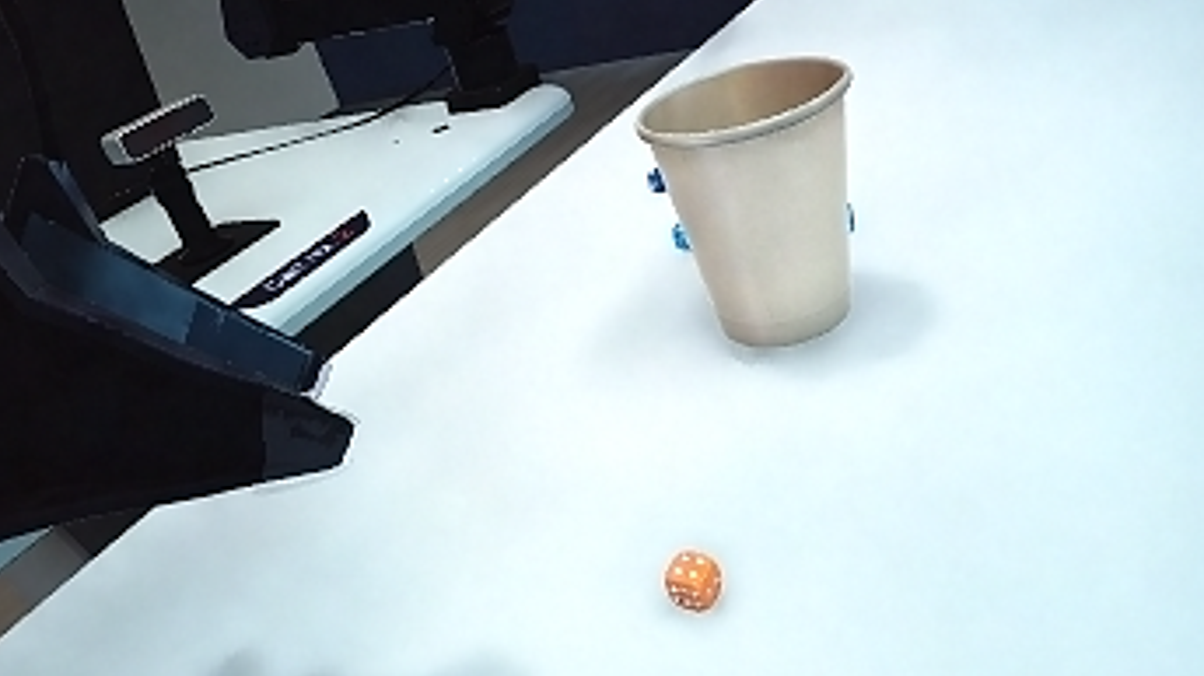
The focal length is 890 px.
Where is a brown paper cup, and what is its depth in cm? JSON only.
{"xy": [782, 225], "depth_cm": 31.3}
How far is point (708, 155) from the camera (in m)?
0.302
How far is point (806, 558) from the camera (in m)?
0.252
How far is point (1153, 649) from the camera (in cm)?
19.9
